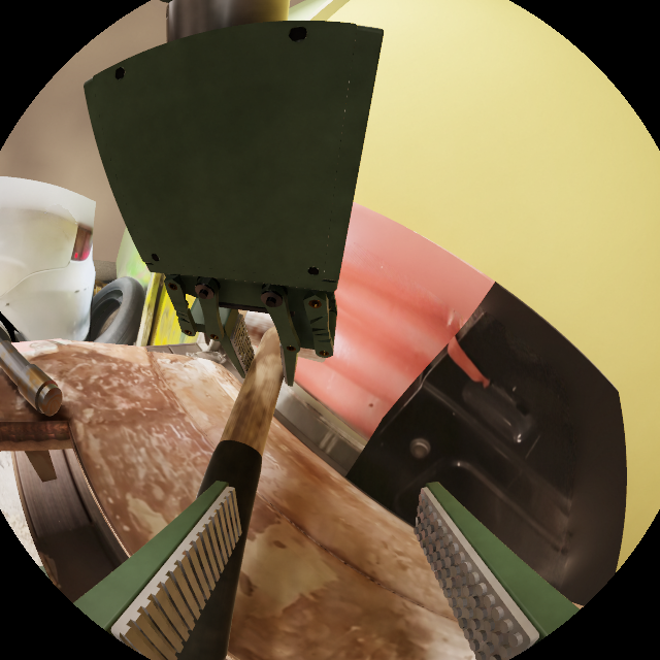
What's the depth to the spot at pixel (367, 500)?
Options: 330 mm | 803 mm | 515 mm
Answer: 330 mm
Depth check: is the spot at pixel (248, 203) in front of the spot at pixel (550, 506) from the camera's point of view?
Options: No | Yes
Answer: Yes
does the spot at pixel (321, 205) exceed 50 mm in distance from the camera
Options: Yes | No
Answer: Yes
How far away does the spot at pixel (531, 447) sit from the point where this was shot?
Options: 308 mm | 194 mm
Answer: 308 mm
